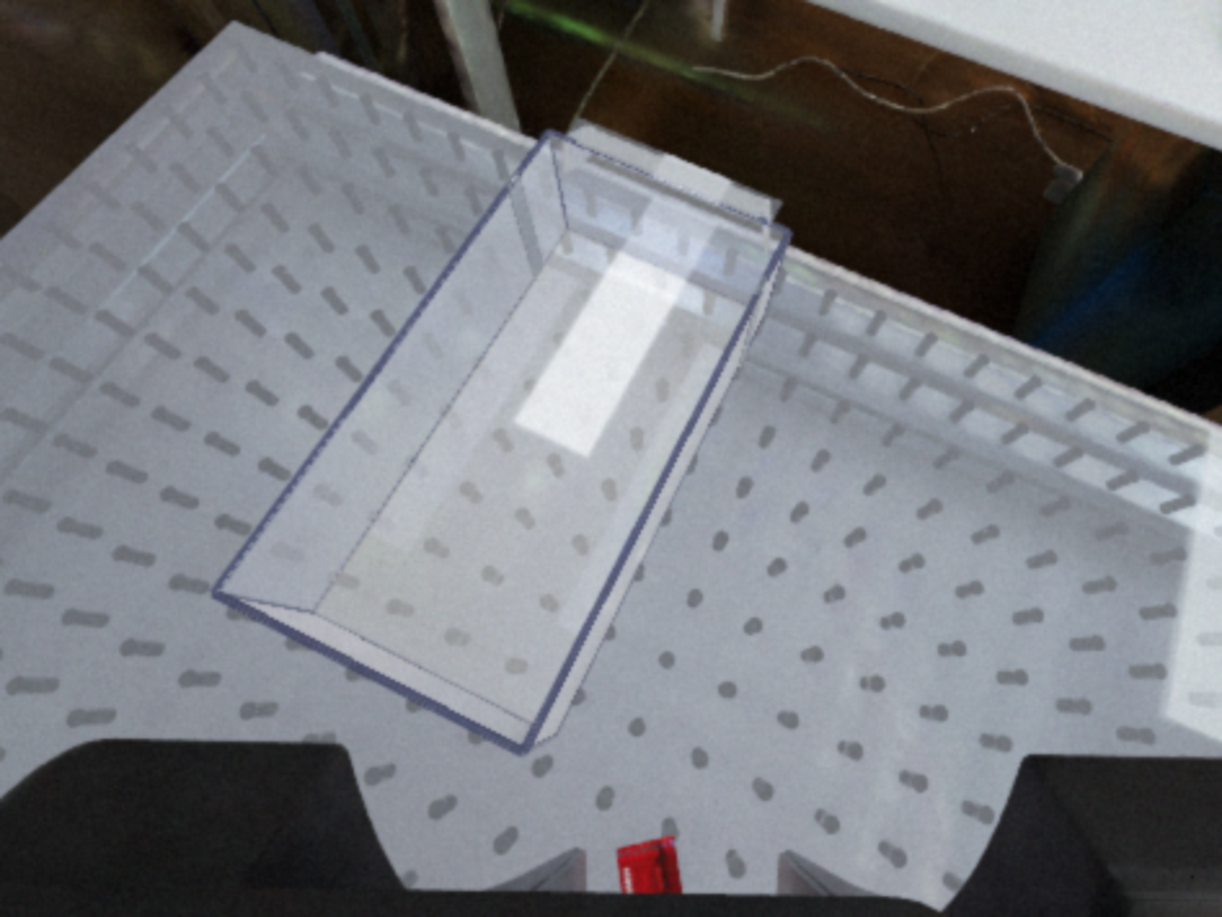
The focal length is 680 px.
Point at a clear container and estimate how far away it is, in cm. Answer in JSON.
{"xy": [548, 355], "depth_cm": 29.1}
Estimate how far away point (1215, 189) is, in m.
0.744
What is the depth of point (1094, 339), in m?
1.010
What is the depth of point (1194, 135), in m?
0.468
